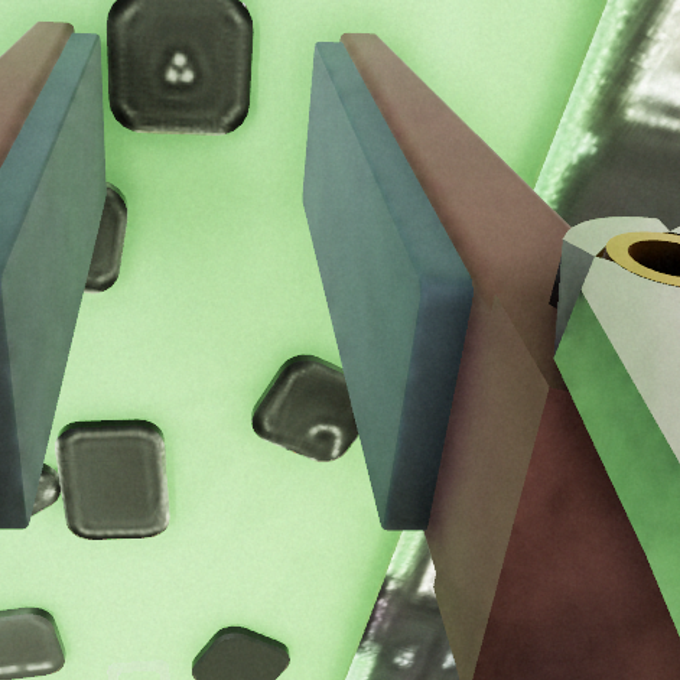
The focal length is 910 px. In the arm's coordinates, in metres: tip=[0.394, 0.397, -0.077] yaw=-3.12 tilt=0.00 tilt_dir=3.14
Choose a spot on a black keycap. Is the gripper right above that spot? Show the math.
Black keycap: pixel (230, 669)
Going straight down, the gripper lands at: (206, 109)
Error right in the picture ≈ 0.007 m
Error up in the picture ≈ -0.102 m
Picture right, in the arm's axes = (cos(yaw), sin(yaw)) = (cos(-3.12), sin(-3.12)) = (-1.000, -0.022)
Picture up, in the arm's axes = (-sin(yaw), cos(yaw)) = (0.022, -1.000)
Move = error right * picture right + error up * picture up = 0.007 * (-1.000, -0.022) + (-0.102) * (0.022, -1.000) = (-0.009, 0.102) m
Goal = tip + move = (0.394, 0.397) + (-0.009, 0.102) = (0.385, 0.499) m
Distance to move = sqrt((-0.009)^2 + 0.102^2) = 0.102 m
Lined up (within 0.02 m)? 0.102 >= 0.02, so no
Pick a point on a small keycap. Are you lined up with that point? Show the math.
Small keycap: pixel (298, 410)
Going straight down, the gripper lands at: (206, 109)
Error right in the picture ≈ 0.014 m
Error up in the picture ≈ -0.044 m
Picture right, in the arm's axes = (cos(yaw), sin(yaw)) = (cos(-3.12), sin(-3.12)) = (-1.000, -0.022)
Picture up, in the arm's axes = (-sin(yaw), cos(yaw)) = (0.022, -1.000)
Move = error right * picture right + error up * picture up = 0.014 * (-1.000, -0.022) + (-0.044) * (0.022, -1.000) = (-0.015, 0.044) m
Goal = tip + move = (0.394, 0.397) + (-0.015, 0.044) = (0.379, 0.441) m
Distance to move = sqrt((-0.015)^2 + 0.044^2) = 0.046 m
Lined up (within 0.02 m)? 0.046 >= 0.02, so no
